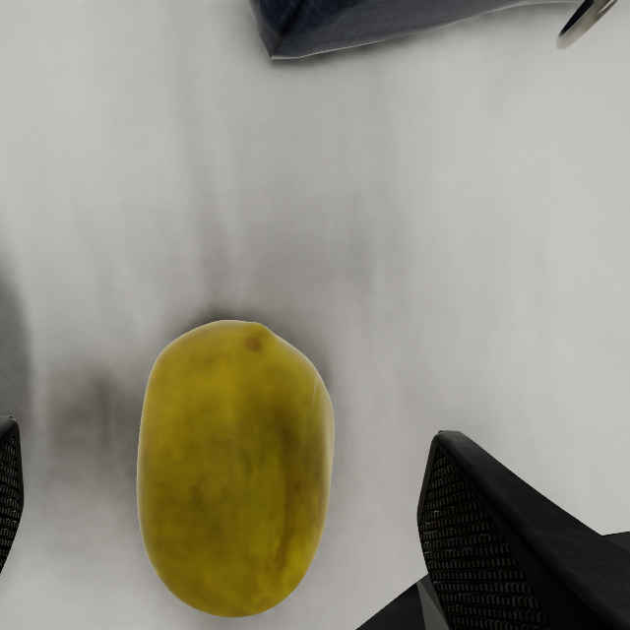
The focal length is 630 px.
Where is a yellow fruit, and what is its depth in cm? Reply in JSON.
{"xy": [248, 400], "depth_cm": 12.9}
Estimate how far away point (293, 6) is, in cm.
13.9
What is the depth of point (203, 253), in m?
0.173
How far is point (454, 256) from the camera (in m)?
0.173
